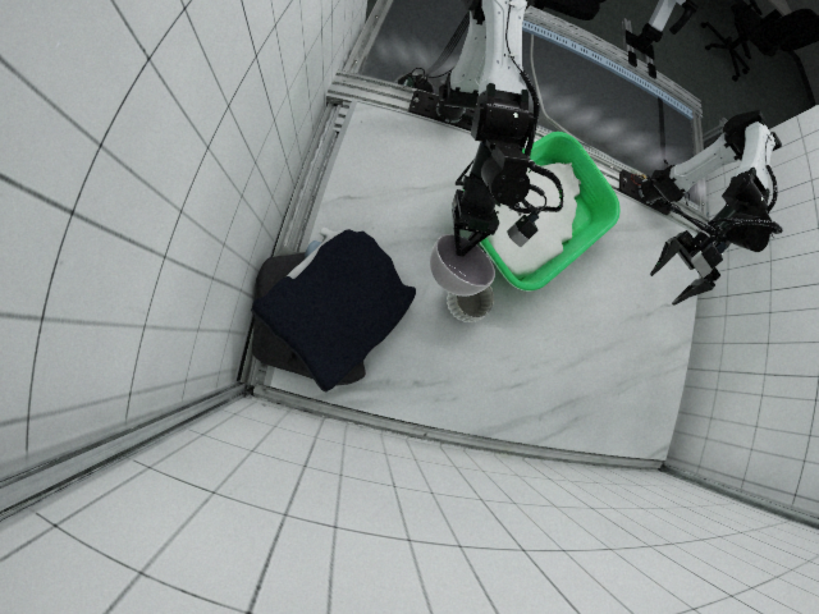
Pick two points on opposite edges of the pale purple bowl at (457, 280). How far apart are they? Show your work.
Actual size ~ 11.2 cm
Edges: (431, 254), (492, 281)
Size in pixels = sqrt((492 - 431)**2 + (281 - 254)**2) = 67 px
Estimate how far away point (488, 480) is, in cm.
63.9
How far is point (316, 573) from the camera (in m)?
0.251
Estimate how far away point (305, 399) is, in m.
0.797
